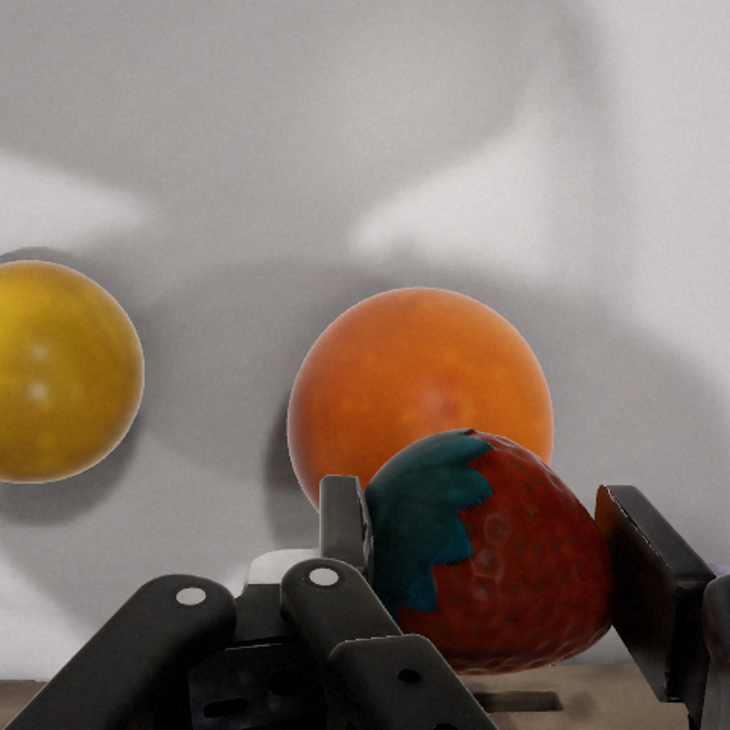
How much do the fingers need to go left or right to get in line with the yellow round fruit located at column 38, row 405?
Around 9.8 centimetres to the left.
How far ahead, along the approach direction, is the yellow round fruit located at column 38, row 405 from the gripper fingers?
Approximately 4.0 centimetres.
